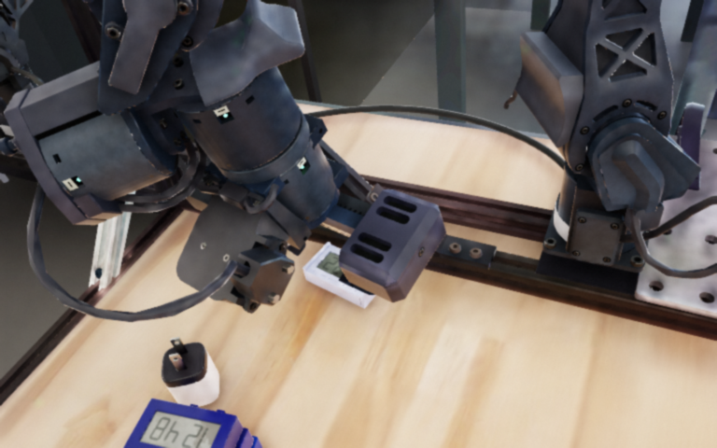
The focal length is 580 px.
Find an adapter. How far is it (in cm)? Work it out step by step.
Location: (197, 370)
Opposite edges: (161, 371), (218, 371)
Span in pixels = 218 - 161 = 57 px
Physical span: about 4.0 cm
Distance from the camera = focal length * physical span / span in pixels = 580 * 4.0 / 57 = 40.7 cm
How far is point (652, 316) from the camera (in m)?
0.39
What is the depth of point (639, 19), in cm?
28.5
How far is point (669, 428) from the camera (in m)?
0.34
